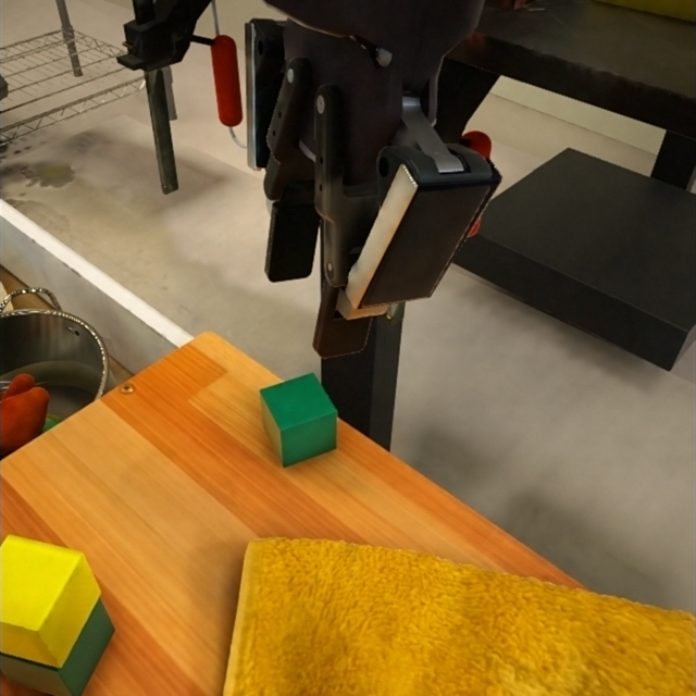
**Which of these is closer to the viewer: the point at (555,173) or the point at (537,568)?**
The point at (537,568) is closer to the camera.

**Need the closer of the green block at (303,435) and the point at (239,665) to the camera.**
The point at (239,665), by the look of it.

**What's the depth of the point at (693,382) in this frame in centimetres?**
Depth: 120.3 cm.

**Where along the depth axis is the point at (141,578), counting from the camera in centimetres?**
It's roughly 29.8 cm from the lens.

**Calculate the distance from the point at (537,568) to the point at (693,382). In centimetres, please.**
The distance is about 103.6 cm.

